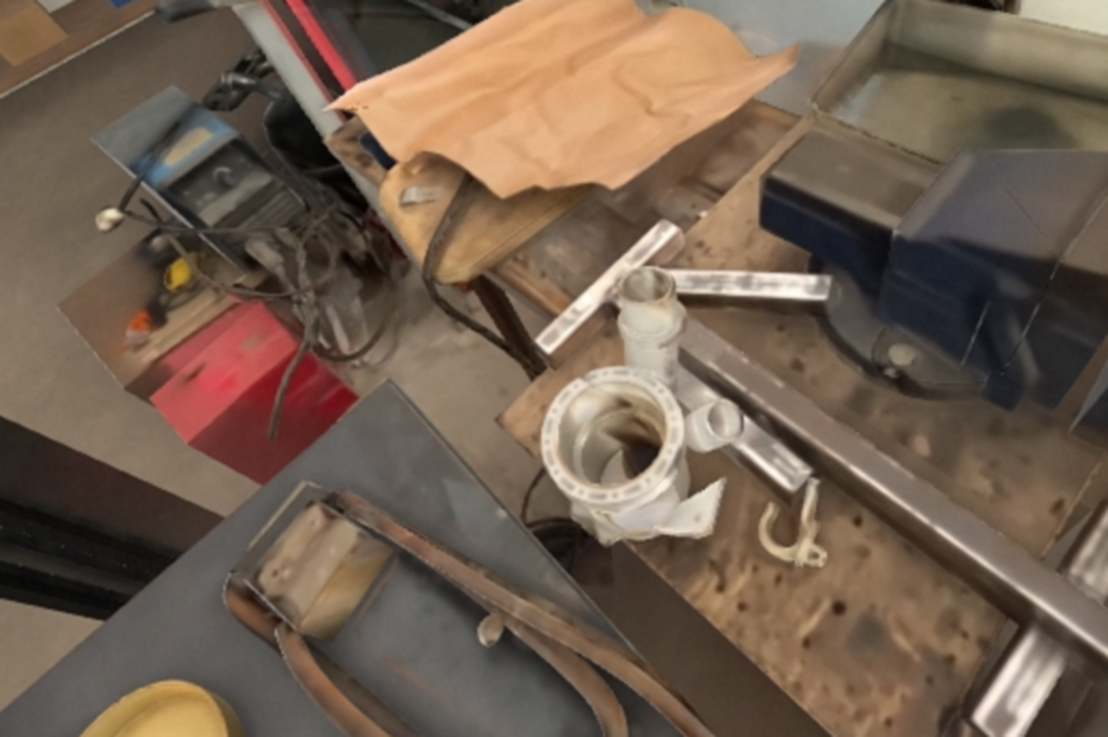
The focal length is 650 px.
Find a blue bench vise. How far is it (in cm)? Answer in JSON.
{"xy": [1036, 284], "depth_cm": 30.5}
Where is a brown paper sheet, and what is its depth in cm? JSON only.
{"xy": [595, 99], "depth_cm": 63.5}
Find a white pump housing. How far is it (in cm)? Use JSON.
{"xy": [608, 476], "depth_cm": 40.0}
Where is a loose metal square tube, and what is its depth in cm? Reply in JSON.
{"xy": [778, 299], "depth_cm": 42.4}
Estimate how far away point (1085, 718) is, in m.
0.374
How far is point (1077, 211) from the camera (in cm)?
30.1
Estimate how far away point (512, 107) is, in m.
0.646
